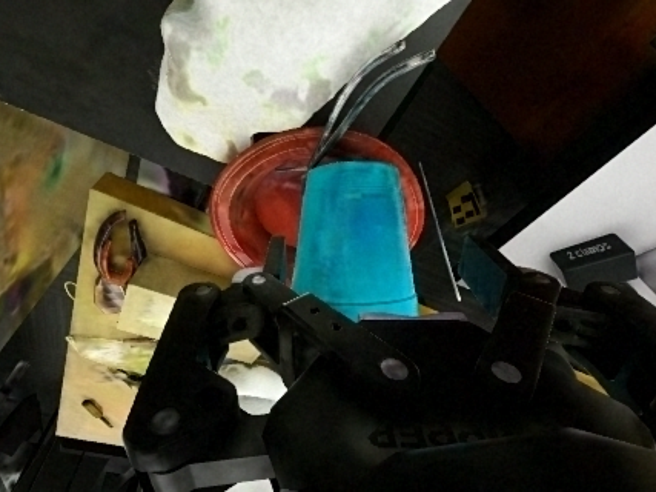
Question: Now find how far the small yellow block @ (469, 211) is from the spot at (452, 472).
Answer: 130 cm

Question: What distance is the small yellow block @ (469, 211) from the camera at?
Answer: 123 cm

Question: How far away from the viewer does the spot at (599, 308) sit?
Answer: 11 cm

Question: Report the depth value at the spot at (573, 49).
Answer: 91 cm

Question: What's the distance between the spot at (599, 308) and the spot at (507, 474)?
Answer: 10 cm

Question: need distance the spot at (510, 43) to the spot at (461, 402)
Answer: 108 cm

